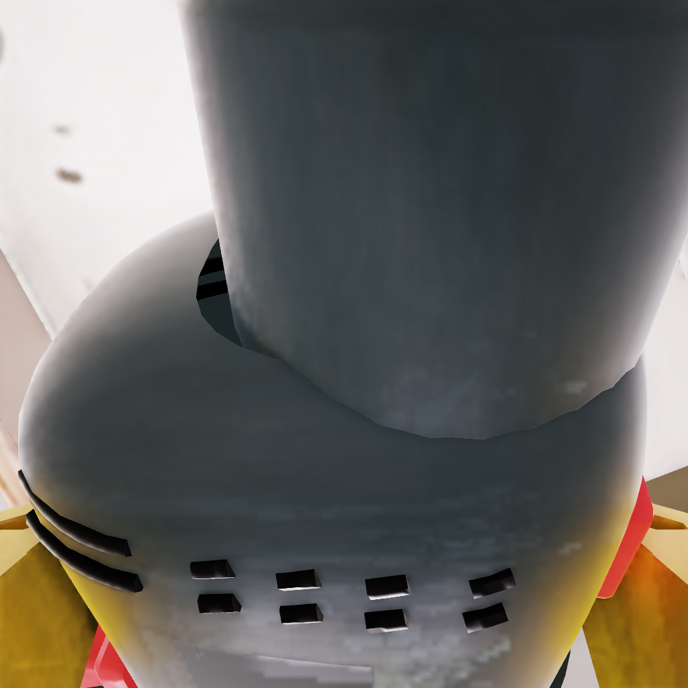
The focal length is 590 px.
What is the distance between the camera and point (299,361)? I need it in centimeters. Answer in JSON.
Answer: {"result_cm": 4.9}
Point (107,23): more than 30 cm from the lens or not? Answer in JSON.
Answer: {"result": false}
What is the Euclidean distance between point (265,494) and point (622,548)? I need it in centimeters. Answer in JSON.
Answer: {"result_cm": 4.2}
From the camera, how far is point (102,153)? I need it in centimeters. Answer in JSON.
Answer: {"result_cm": 19.3}
What's the depth of point (161,674) in this frame? I need it in centimeters. Answer in JSON.
Answer: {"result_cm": 7.5}
Check: point (130,166) nearer than 8.4 cm to camera? Answer in JSON.
Answer: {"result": false}
